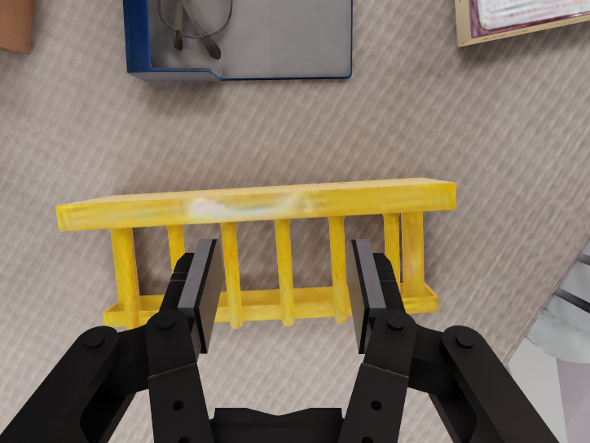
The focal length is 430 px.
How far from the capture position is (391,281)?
146 mm

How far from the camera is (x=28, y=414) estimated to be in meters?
0.102

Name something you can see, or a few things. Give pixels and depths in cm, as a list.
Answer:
- eyeglasses (186, 13): 26.4 cm
- yellow rack (204, 201): 23.0 cm

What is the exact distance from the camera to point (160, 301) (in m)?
0.310

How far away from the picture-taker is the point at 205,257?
15.0 centimetres

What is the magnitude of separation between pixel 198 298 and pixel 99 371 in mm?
34

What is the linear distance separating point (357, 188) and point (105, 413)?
153mm

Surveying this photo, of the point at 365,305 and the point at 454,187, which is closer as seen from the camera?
the point at 365,305

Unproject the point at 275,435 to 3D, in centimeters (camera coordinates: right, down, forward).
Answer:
(-0.4, 4.9, 9.9)

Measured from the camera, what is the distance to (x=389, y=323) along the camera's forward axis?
0.403 feet

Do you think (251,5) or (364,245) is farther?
(251,5)

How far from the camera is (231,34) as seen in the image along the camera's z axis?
281mm

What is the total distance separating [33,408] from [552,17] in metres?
0.313

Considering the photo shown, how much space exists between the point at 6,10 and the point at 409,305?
30.9 cm

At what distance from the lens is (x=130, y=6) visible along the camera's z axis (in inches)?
9.95

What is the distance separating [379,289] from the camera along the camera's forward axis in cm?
13.8

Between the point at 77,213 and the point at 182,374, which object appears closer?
the point at 182,374

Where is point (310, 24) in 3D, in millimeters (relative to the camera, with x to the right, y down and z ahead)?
(10, -128, 279)
